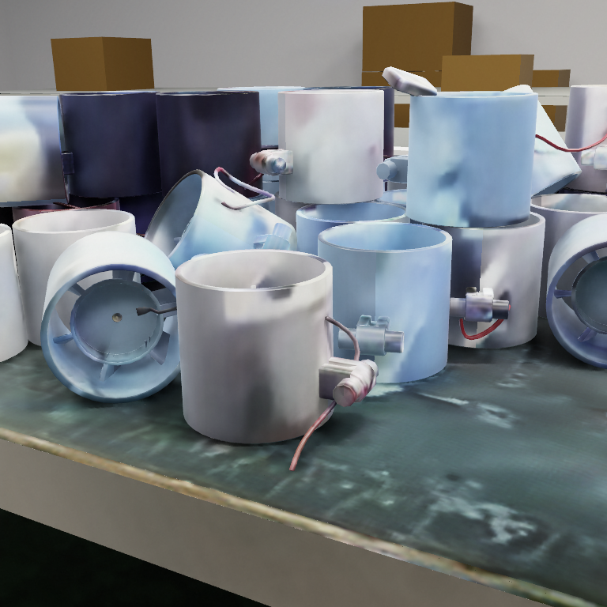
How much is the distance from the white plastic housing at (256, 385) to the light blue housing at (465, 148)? Taking depth into account, the white plastic housing at (256, 385) and the light blue housing at (465, 148) are 141mm apart.
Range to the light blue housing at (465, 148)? The distance between the lens and the light blue housing at (465, 148) is 308mm.
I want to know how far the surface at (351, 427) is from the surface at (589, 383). The segment joining the surface at (351, 427) and the surface at (589, 383) has a length of 105mm.
